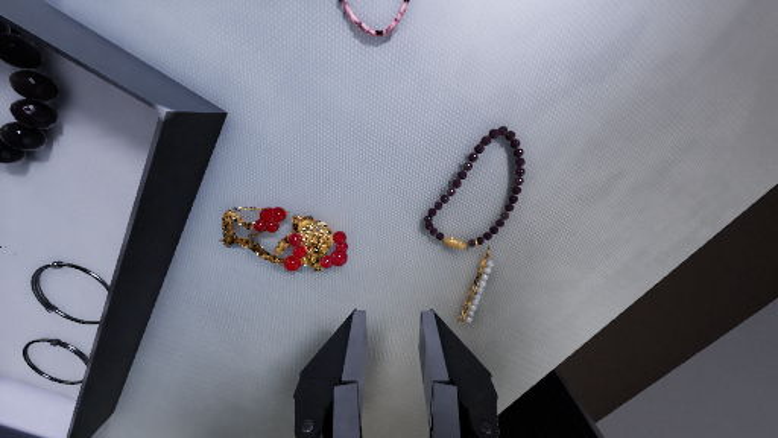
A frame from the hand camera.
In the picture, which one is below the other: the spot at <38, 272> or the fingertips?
The fingertips appear below the spot at <38, 272> in the picture.
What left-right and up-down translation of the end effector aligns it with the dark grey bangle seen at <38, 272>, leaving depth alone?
In the plane at right angles to the fingers, the tool must move to align with the dark grey bangle seen at <38, 272> by 24.4 cm to the left and 0.3 cm up.
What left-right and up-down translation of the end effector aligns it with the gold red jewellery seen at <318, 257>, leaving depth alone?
In the plane at right angles to the fingers, the tool must move to align with the gold red jewellery by 5.0 cm to the left and 1.5 cm up.
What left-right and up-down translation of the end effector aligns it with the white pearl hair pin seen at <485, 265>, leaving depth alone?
In the plane at right angles to the fingers, the tool must move to align with the white pearl hair pin seen at <485, 265> by 6.4 cm to the right and 0.8 cm up.
